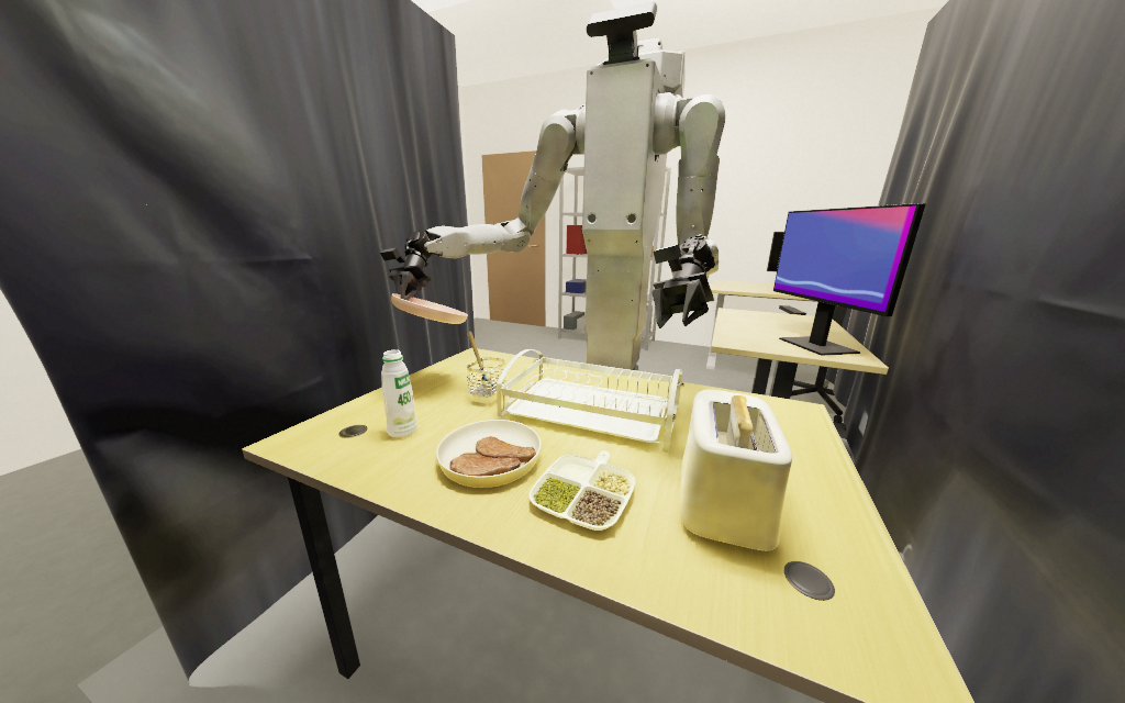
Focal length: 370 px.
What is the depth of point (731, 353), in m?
1.53
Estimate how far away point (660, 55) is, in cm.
105.4
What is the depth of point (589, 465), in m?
0.74
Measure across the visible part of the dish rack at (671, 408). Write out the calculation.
Physical size ≈ 42.8 cm
Edge pixels: (501, 374), (676, 411)
Apparent size = √((676 − 501)² + (411 − 374)²) = 179 px
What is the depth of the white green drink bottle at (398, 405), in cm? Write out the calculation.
Physical size ≈ 19.9 cm
Edge pixels: (392, 350), (403, 437)
Apparent size = √((403 − 392)² + (437 − 350)²) = 88 px
Distance from the camera = focal length × physical size ÷ apparent size = 370 × 19.9 ÷ 88 = 83.7 cm
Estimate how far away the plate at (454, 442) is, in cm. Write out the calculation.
Physical size ≈ 20.9 cm
Edge pixels: (436, 453), (539, 453)
Apparent size = 539 − 436 = 103 px
Distance from the camera = focal length × physical size ÷ apparent size = 370 × 20.9 ÷ 103 = 75.1 cm
